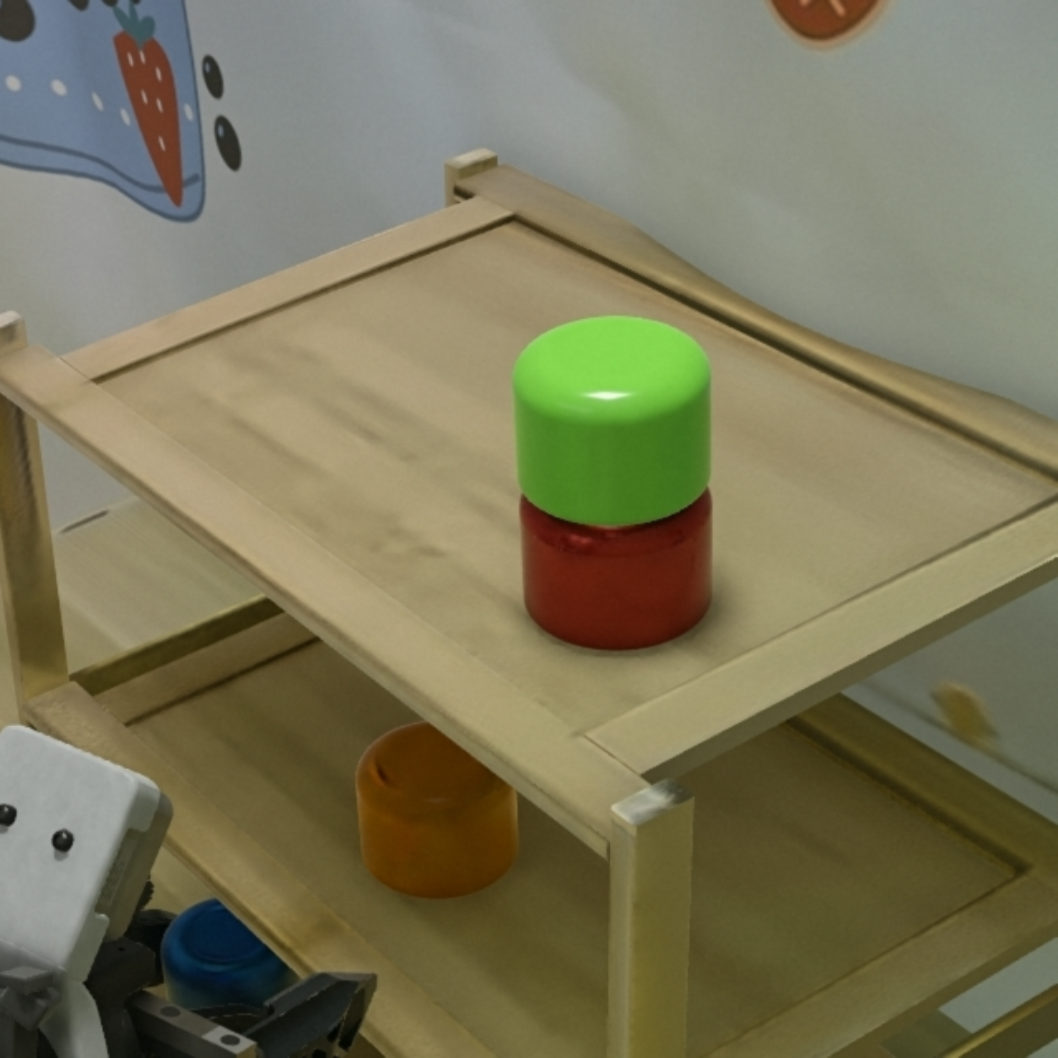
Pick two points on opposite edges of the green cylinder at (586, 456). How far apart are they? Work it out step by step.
Physical span ≈ 5.1 cm
Edges: (515, 459), (710, 453)
Apparent span = sqrt((710 - 515)^2 + (459 - 453)^2) = 195 px
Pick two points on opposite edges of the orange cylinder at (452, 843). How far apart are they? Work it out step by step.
Physical span ≈ 5.1 cm
Edges: (362, 846), (519, 841)
Apparent span = sqrt((519 - 362)^2 + (846 - 841)^2) = 157 px
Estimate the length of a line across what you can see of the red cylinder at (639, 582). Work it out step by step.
Physical span ≈ 5.1 cm
Edges: (522, 584), (712, 581)
Apparent span = sqrt((712 - 522)^2 + (584 - 581)^2) = 190 px
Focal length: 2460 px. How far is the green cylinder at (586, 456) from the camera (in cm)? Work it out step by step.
Distance = focal length * physical span / apparent span = 2460 * 5.1 / 195 = 64.3 cm
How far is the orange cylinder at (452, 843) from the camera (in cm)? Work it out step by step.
Distance = focal length * physical span / apparent span = 2460 * 5.1 / 157 = 79.9 cm
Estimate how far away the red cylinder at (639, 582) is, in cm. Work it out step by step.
Distance = focal length * physical span / apparent span = 2460 * 5.1 / 190 = 66.0 cm
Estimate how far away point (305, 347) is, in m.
0.831
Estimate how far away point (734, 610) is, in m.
0.675
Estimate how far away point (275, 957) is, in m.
0.909
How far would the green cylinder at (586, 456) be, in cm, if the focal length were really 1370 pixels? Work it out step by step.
Distance = focal length * physical span / apparent span = 1370 * 5.1 / 195 = 35.8 cm
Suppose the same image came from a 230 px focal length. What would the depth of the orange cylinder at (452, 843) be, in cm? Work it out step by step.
Distance = focal length * physical span / apparent span = 230 * 5.1 / 157 = 7.5 cm
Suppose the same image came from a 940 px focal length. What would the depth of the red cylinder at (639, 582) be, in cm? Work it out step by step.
Distance = focal length * physical span / apparent span = 940 * 5.1 / 190 = 25.2 cm
